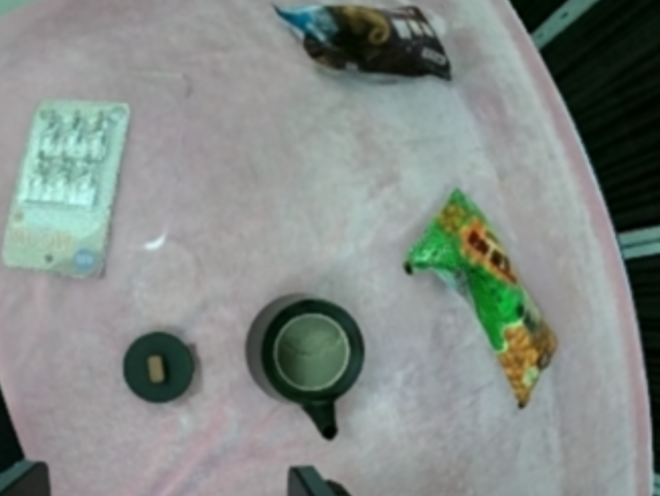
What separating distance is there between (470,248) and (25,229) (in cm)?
40.5

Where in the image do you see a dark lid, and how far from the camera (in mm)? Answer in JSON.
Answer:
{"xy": [152, 371], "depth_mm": 326}

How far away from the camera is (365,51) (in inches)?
16.47

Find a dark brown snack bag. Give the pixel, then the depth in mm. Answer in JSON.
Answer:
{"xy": [326, 27], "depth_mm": 411}

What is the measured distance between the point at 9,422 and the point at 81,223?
34.8cm

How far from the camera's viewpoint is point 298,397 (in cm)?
32.1

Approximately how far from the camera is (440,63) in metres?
0.467

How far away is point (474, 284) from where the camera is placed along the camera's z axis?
15.30 inches

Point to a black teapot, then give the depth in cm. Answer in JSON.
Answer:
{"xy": [298, 328], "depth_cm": 38.2}

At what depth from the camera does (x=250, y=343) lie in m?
0.354

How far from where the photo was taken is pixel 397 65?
0.442 metres

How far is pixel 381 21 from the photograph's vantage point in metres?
0.413

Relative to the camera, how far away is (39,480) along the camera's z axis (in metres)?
0.092

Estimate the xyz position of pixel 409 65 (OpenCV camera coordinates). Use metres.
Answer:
(0.092, -0.192, 0.450)

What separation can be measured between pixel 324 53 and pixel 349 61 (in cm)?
2.5

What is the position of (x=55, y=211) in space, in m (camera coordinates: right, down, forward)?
(-0.242, -0.040, 0.349)
